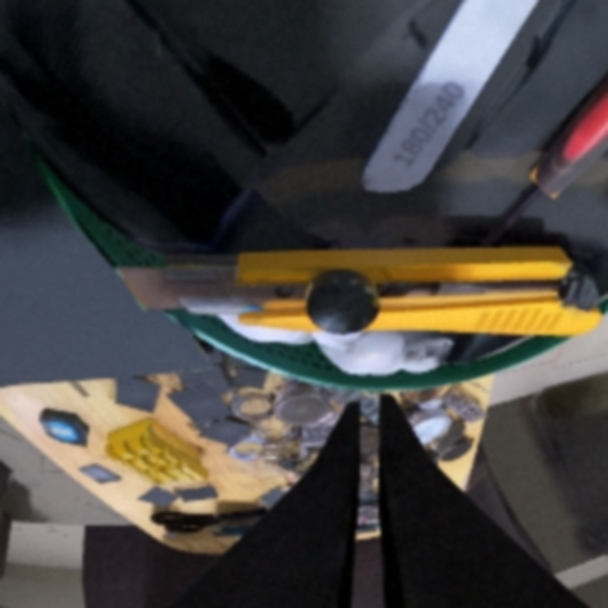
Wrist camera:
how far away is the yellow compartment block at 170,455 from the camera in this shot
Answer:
~0.349m
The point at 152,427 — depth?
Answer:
~0.344m
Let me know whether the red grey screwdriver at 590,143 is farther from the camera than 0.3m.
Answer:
no
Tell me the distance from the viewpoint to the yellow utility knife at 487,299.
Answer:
~0.167m
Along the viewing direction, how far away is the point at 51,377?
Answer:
~0.306m
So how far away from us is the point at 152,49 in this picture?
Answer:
~0.111m
